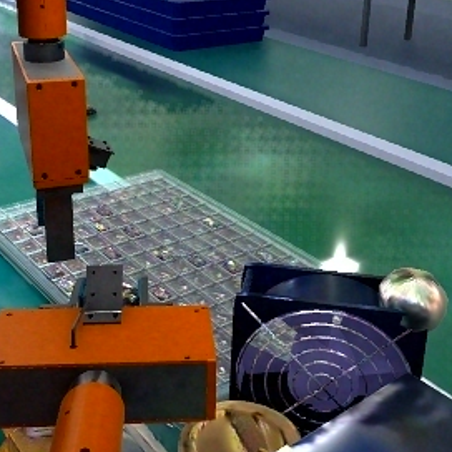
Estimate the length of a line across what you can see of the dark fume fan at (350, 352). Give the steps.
Physical size: about 15.2 cm
Endpoints: (231, 348), (423, 355)
Apparent size = sqrt((423 - 231)^2 + (355 - 348)^2) = 192 px
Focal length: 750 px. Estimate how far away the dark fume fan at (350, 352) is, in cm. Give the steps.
Depth = focal length * physical size / apparent size = 750 * 15.2 / 192 = 59.4 cm
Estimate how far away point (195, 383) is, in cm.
49.4
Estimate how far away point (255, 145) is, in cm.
140.9
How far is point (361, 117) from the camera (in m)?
1.542
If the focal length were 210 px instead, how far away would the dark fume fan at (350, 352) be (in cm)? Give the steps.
Depth = focal length * physical size / apparent size = 210 * 15.2 / 192 = 16.6 cm
